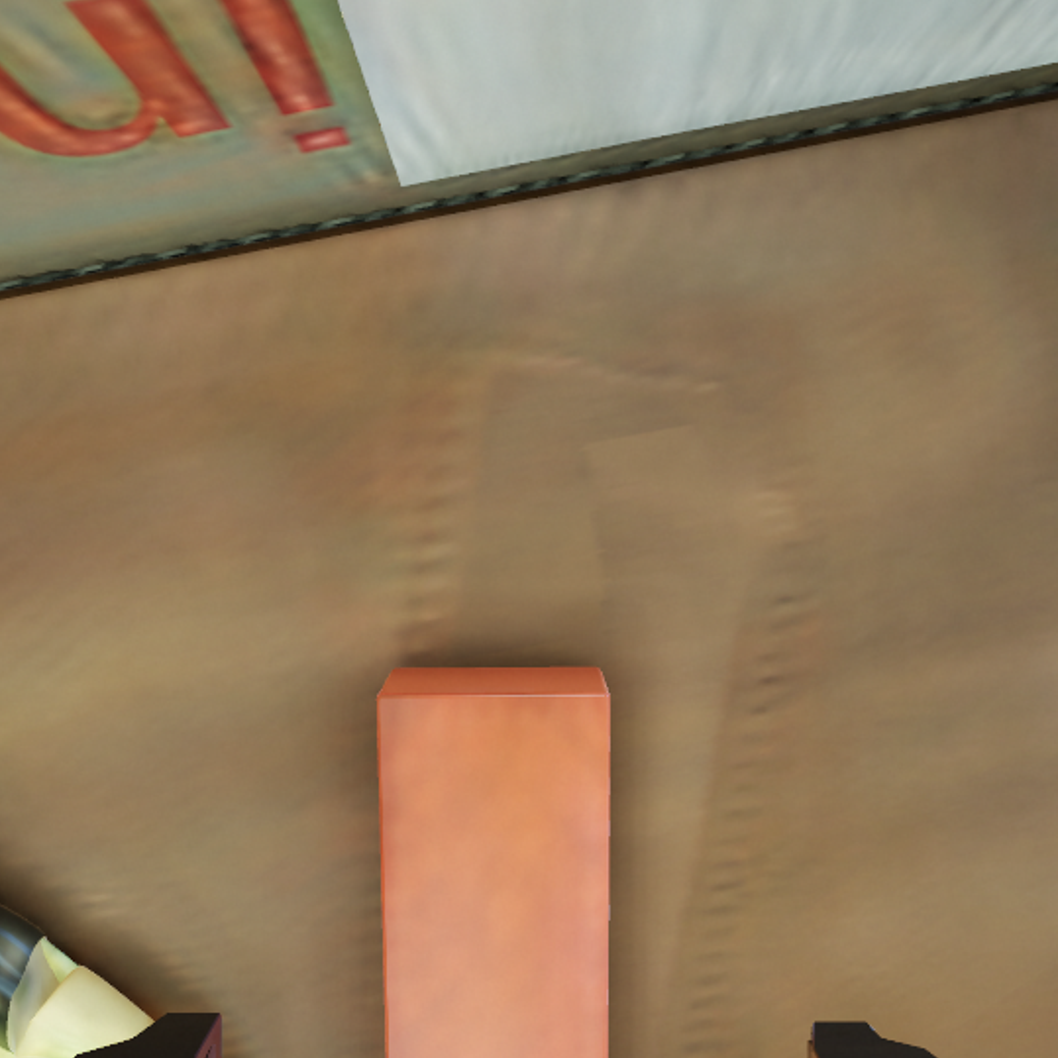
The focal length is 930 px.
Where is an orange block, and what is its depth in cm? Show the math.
Position in the image: (511, 998)
Edges: (382, 925), (608, 925)
Apparent size = 608 - 382 = 226 px
Physical size: about 2.8 cm
Depth = focal length * physical size / apparent size = 930 * 2.8 / 226 = 11.5 cm
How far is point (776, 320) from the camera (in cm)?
12.0
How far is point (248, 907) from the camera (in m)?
0.129
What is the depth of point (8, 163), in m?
0.094
